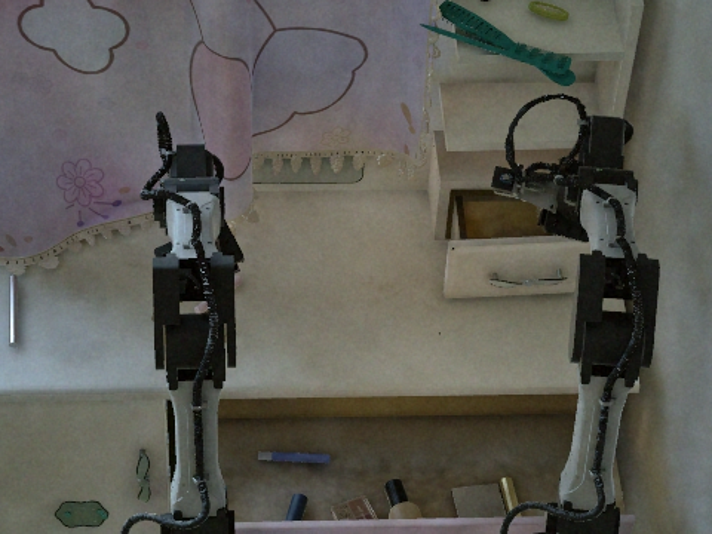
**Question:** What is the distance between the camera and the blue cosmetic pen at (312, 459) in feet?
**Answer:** 8.9 ft

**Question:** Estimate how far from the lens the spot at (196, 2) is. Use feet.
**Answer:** 8.5 ft

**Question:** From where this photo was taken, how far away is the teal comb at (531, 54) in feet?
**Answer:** 8.4 ft

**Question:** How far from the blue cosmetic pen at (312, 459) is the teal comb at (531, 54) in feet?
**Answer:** 2.1 ft

